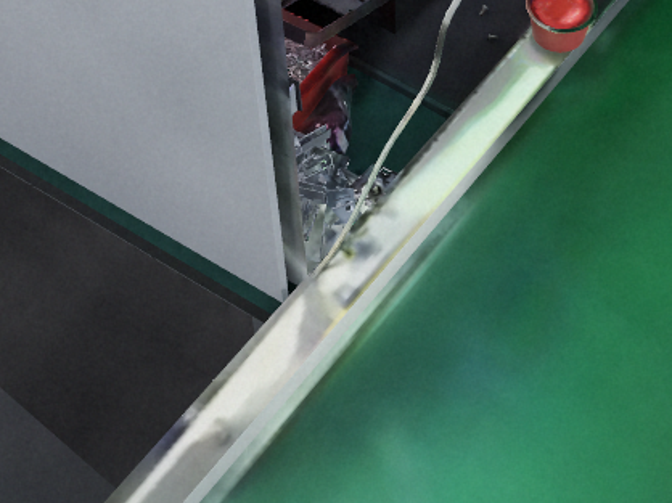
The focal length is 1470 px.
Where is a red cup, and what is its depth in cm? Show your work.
Location: (569, 2)
Edges: (530, 16), (596, 16)
Apparent span = 596 - 530 = 66 px
Real span ~ 6.7 cm
Depth = focal length * real span / apparent span = 1470 * 6.7 / 66 = 149.2 cm
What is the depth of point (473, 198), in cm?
146.8
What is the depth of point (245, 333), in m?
2.24
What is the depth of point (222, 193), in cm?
131.9
